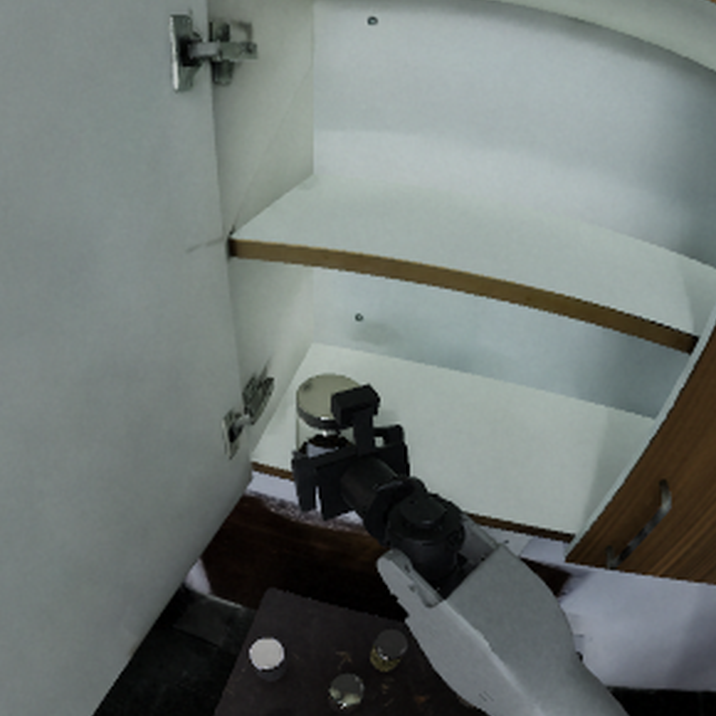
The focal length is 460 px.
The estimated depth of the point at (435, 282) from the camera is 15.1 inches.
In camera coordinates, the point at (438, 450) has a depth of 23.7 inches.
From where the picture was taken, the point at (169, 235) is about 12.2 inches away.
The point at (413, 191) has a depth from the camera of 22.3 inches.
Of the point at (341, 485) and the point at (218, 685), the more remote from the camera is the point at (218, 685).
